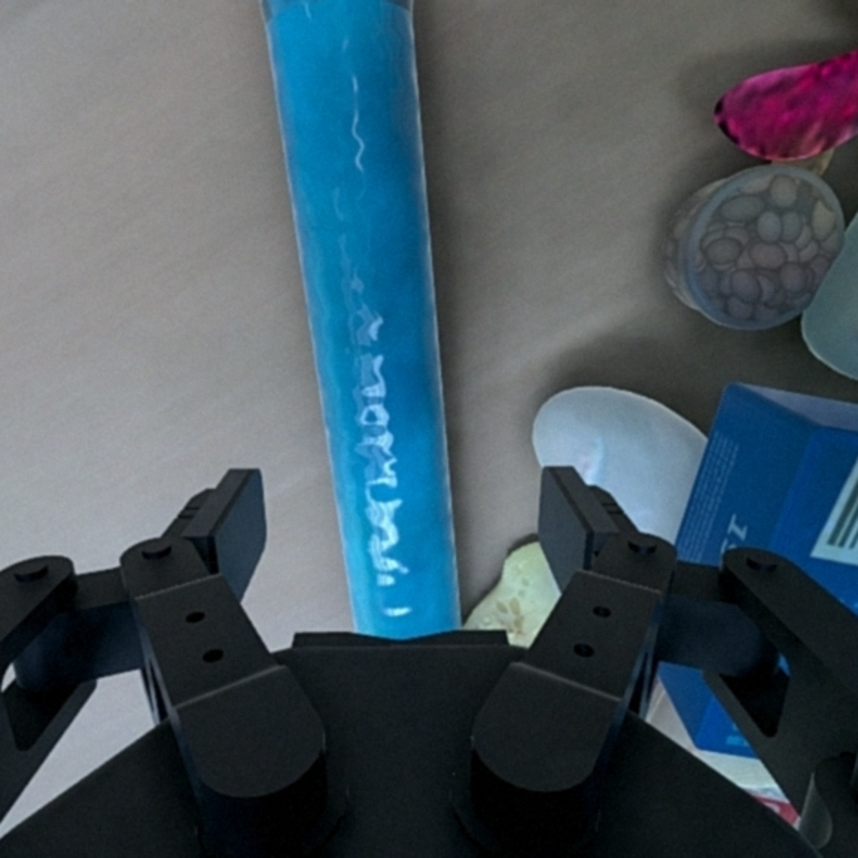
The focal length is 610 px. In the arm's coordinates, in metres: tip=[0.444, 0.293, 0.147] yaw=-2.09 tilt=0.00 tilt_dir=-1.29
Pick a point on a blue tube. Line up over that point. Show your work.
Blue tube: at (358, 146)
Going straight down, the gripper lands at: (402, 428)
Offset right in the picture ~ -0.012 m
Offset up in the picture ~ 0.089 m
Picture right, in the arm's axes = (cos(yaw), sin(yaw)) = (cos(-2.09), sin(-2.09)) = (-0.496, -0.868)
Picture up, in the arm's axes = (-sin(yaw), cos(yaw)) = (0.868, -0.496)
Move = offset right * picture right + offset up * picture up = -0.012 * (-0.496, -0.868) + 0.089 * (0.868, -0.496) = (0.083, -0.034) m
Target = tip + move = (0.444, 0.293) + (0.083, -0.034) = (0.527, 0.259) m
Length of the move = sqrt(0.083**2 + (-0.034)**2) = 0.090 m
Lined up before the move (within 0.02 m)? 0.090 >= 0.02, so no
